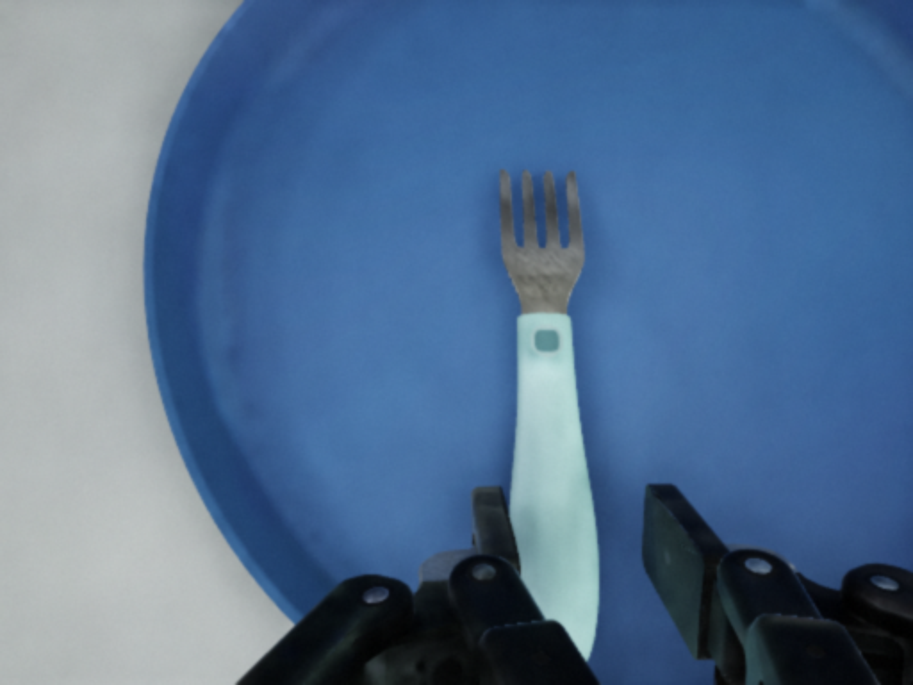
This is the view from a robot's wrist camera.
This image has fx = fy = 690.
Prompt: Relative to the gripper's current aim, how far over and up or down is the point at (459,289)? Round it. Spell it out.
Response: left: three centimetres; up: five centimetres

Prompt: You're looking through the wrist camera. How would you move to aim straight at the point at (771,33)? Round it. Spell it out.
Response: right: seven centimetres; up: thirteen centimetres

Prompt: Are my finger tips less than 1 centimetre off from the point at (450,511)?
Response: no

